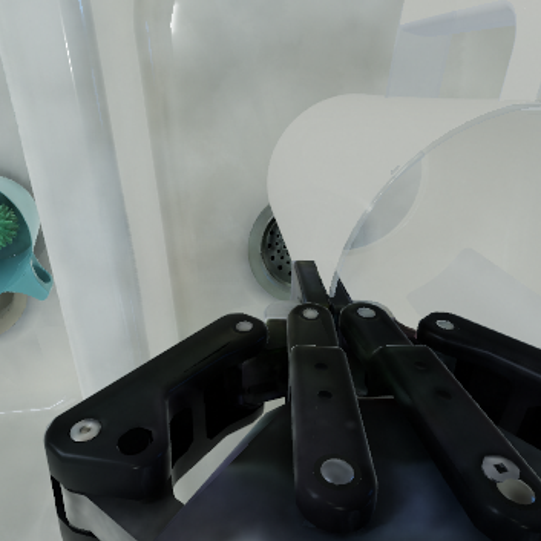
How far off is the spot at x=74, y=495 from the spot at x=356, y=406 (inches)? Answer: Approximately 2.1 in
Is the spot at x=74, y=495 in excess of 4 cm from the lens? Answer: Yes
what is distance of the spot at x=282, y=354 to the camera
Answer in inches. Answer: Approximately 4.8 in
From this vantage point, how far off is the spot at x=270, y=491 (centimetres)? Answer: Approximately 7.7 cm
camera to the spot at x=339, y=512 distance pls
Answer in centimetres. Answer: Approximately 6.9 cm
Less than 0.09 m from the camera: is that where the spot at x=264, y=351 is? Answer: No
